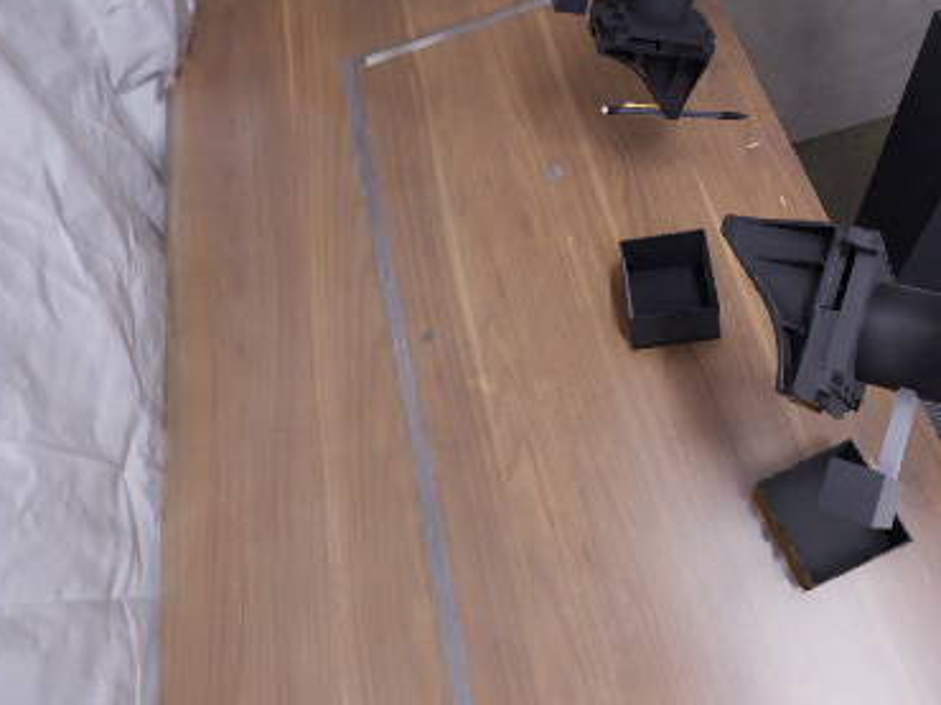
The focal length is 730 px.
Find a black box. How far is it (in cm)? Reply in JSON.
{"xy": [652, 296], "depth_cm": 74.8}
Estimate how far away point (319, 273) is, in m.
0.83
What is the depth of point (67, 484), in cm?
61.0
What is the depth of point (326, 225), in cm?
85.9
